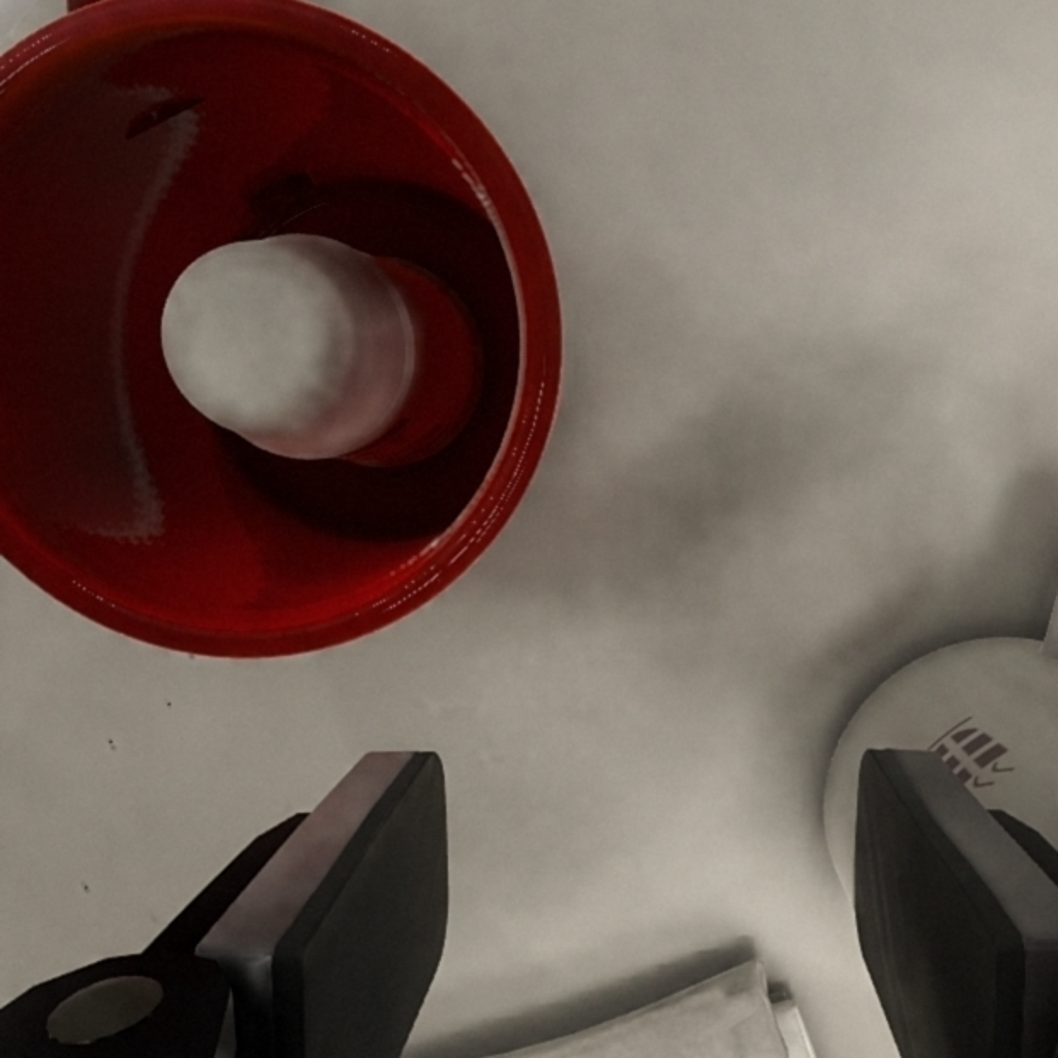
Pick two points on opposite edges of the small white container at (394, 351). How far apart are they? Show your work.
True size ~ 3.6 cm
Edge pixels: (295, 458), (348, 245)
Size in pixels = sqrt((348 - 295)**2 + (458 - 245)**2) = 219 px
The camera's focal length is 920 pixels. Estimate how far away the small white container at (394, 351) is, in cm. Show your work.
Distance from the camera = focal length * true size / size in pixels = 920 * 3.6 / 219 = 15.1 cm
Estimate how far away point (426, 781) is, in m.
0.086
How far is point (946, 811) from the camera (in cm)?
7.4
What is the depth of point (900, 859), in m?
0.076
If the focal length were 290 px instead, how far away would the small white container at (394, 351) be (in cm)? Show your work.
Distance from the camera = focal length * true size / size in pixels = 290 * 3.6 / 219 = 4.8 cm
